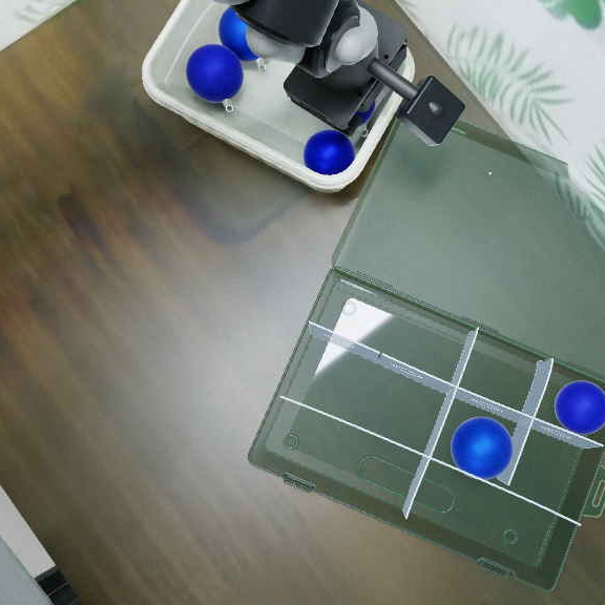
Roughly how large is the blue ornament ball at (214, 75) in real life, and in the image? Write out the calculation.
True span: about 5.4 cm
Edge pixels: (187, 66), (242, 84)
Span in the image = sqrt((242 - 187)^2 + (84 - 66)^2) = 58 px
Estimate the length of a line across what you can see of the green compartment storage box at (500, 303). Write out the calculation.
True span: about 39.6 cm
Edge pixels: (404, 531), (562, 160)
Span in the image = sqrt((562 - 404)^2 + (531 - 160)^2) = 403 px
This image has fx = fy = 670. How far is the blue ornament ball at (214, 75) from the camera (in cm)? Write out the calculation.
Distance = focal length * true span / span in the image = 670 * 5.4 / 58 = 62.4 cm
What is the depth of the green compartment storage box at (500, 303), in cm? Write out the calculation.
Distance = focal length * true span / span in the image = 670 * 39.6 / 403 = 65.8 cm
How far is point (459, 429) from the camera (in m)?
0.614
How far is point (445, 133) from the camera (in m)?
0.558
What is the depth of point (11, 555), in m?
0.427
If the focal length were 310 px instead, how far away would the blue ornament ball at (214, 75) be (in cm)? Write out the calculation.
Distance = focal length * true span / span in the image = 310 * 5.4 / 58 = 28.9 cm
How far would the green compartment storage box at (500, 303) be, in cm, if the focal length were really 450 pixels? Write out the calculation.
Distance = focal length * true span / span in the image = 450 * 39.6 / 403 = 44.2 cm
